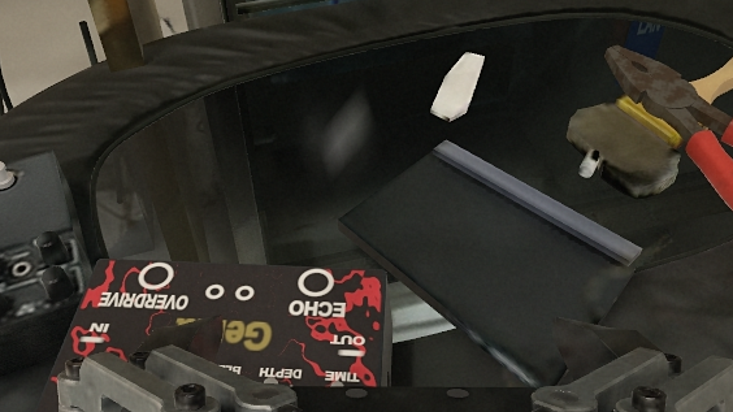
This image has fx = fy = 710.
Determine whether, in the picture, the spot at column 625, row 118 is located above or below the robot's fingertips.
Above.
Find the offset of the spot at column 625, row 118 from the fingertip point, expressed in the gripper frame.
16.3 cm to the right, 5.8 cm up, 23.5 cm forward.
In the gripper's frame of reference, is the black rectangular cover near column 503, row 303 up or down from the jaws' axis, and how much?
3.1 cm down.
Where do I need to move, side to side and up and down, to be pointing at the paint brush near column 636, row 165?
15.8 cm to the right, 3.1 cm up.
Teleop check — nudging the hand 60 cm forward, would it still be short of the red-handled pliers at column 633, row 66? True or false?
False.
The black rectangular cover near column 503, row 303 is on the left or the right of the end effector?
Right.
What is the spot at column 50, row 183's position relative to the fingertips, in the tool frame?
18.0 cm to the left, 2.3 cm up, 16.3 cm forward.
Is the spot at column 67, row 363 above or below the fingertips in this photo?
Below.
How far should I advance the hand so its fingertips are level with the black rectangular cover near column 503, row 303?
12.0 cm.
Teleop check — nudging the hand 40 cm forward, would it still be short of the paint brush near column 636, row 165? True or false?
False.
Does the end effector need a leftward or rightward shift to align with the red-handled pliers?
Right.
